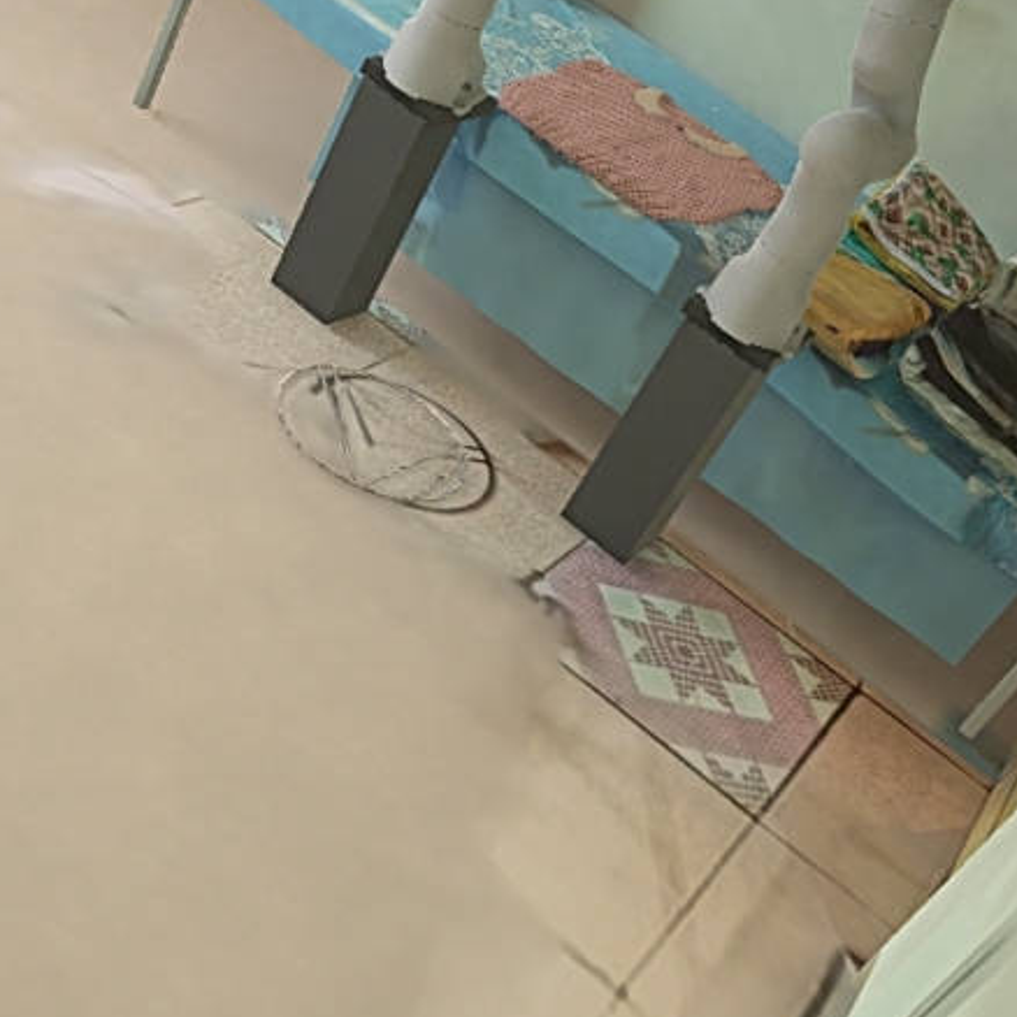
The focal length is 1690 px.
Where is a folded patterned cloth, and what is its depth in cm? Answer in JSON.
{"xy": [918, 247], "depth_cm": 311.1}
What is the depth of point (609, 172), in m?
2.995
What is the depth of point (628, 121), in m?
3.239
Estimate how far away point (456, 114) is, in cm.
287.8
